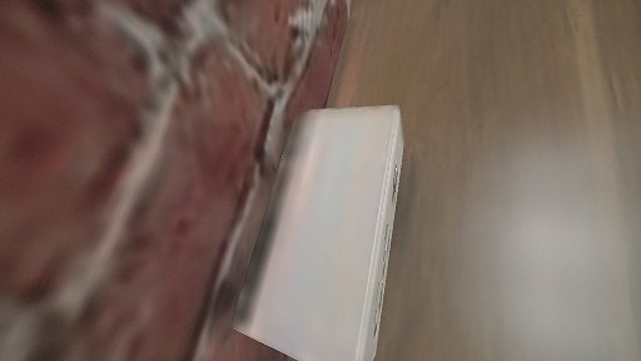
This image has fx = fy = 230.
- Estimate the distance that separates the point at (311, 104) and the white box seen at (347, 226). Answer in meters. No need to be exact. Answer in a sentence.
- The Euclidean distance from the point at (311, 104) to the white box seen at (347, 226) measures 0.12m.
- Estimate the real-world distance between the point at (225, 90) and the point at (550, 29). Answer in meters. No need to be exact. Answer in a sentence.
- Measured in 3D, the distance from the point at (225, 90) to the point at (550, 29) is 0.23m.
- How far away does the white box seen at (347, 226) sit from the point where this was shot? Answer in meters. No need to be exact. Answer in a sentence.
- Looking through the camera, the white box seen at (347, 226) is about 0.12m away.
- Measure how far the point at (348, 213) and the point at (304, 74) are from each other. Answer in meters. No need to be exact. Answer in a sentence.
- Taking depth into account, the point at (348, 213) and the point at (304, 74) are 0.12m apart.
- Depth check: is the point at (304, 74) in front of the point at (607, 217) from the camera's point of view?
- No
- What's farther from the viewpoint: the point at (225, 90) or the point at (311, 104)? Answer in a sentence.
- In this photo, of the point at (225, 90) and the point at (311, 104), the more distant one is the point at (311, 104).
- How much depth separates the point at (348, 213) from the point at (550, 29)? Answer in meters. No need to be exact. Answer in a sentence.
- The range offset of the point at (550, 29) beyond the point at (348, 213) is 0.05m.
